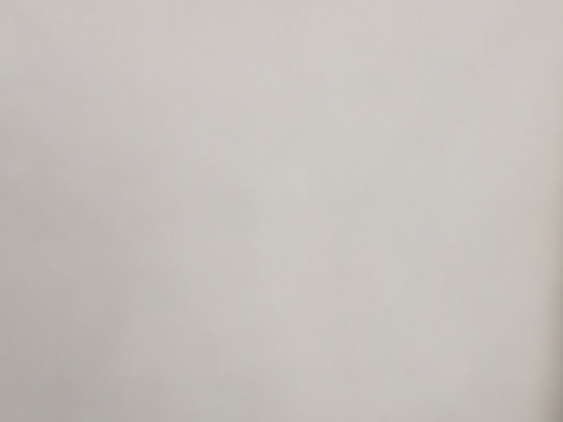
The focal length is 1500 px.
Work out how far the spot at (322, 337) is from the camera's viewpoint. Measure in cm. Number only.
11.8
Along the viewing direction, how far away is the spot at (527, 242)? Measure in cm. Number only.
12.0
At what distance from the camera does the spot at (371, 299) appear? Measure in cm. Number only.
11.9
